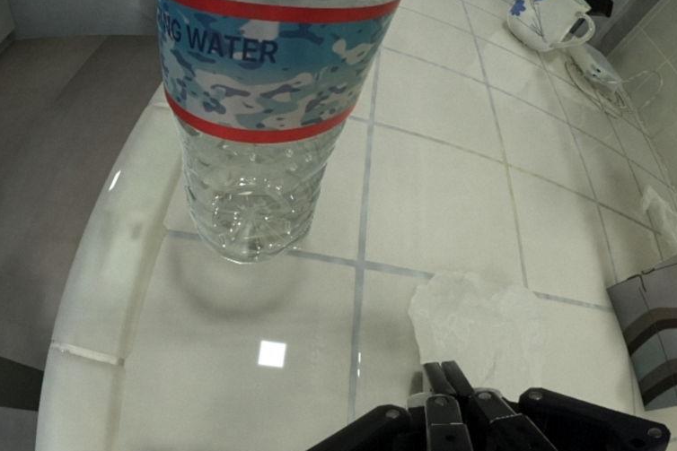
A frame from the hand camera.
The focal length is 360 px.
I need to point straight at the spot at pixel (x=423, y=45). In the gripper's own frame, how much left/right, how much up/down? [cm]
1.9 to the right; 25.6 up

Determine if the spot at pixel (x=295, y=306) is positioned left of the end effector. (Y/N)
Y

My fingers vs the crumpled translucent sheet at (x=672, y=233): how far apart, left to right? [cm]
30.9 to the right

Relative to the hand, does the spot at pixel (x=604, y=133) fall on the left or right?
right

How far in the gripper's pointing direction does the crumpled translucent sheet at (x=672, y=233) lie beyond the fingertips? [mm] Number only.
149

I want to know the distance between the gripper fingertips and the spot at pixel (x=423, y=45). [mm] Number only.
309

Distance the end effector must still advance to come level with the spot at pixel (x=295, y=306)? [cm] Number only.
1.0

